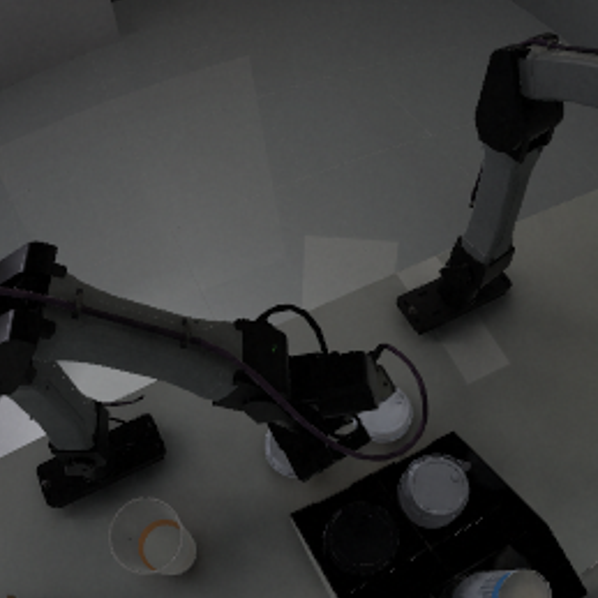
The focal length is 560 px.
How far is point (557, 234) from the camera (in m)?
0.994
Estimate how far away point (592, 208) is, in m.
1.029
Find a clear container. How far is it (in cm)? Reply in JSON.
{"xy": [155, 525], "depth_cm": 70.6}
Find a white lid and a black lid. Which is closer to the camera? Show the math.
White lid: at (428, 483), depth ≈ 72.6 cm
Black lid: at (354, 536), depth ≈ 64.6 cm
Compare the depths: 64.6 < 72.6
Closer: black lid
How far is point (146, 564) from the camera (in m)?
0.683
